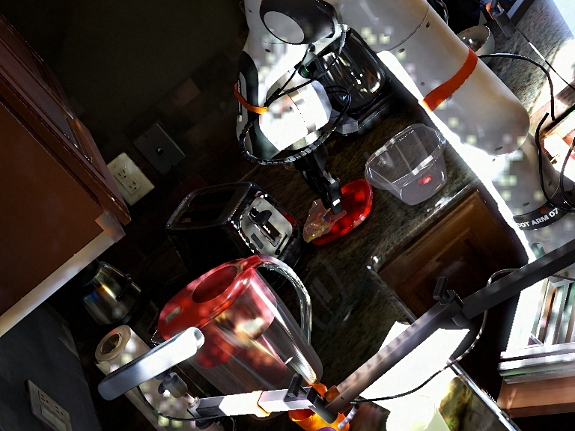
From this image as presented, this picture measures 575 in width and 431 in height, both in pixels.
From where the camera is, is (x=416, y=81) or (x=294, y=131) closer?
(x=416, y=81)

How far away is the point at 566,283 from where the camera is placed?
1853mm

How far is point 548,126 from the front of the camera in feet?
7.086

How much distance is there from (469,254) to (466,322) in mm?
839

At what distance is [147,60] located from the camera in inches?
100.01

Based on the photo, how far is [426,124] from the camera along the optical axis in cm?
237.4

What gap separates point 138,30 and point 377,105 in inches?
22.54

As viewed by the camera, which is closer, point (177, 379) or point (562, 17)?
point (177, 379)

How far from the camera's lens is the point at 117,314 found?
251.5 centimetres

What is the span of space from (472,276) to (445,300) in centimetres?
87.4

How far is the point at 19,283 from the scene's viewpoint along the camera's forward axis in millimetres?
1618

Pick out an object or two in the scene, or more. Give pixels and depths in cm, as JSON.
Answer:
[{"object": "clear container", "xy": [411, 153], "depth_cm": 224.2}]

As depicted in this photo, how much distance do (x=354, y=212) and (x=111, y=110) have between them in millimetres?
662

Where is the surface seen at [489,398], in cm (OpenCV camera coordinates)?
(31.1, 28.2, 169.1)

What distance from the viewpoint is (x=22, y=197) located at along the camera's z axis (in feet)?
5.155

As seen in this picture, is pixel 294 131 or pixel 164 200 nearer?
pixel 294 131

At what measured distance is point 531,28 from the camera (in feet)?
7.887

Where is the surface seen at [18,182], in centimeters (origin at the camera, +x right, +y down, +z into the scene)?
(-38.3, -4.6, 156.2)
